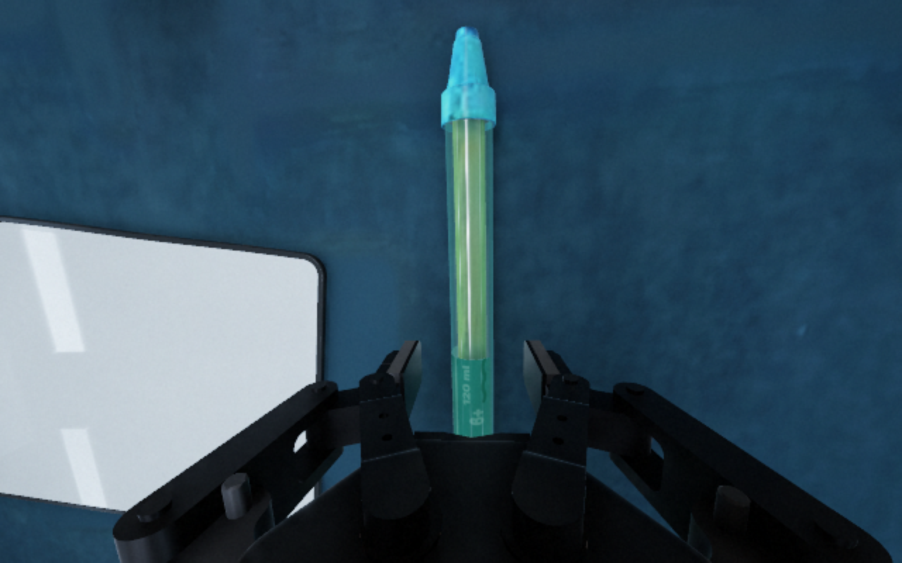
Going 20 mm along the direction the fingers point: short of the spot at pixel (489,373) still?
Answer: yes
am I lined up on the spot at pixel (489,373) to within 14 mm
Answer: no
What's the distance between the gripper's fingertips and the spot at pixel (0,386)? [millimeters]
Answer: about 356 mm
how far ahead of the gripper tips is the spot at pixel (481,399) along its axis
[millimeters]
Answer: about 34 mm
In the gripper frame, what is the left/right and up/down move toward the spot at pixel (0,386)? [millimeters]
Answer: left: 348 mm / down: 55 mm
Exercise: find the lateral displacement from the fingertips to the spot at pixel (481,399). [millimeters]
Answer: right: 6 mm
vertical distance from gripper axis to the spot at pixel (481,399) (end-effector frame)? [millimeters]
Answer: down: 39 mm
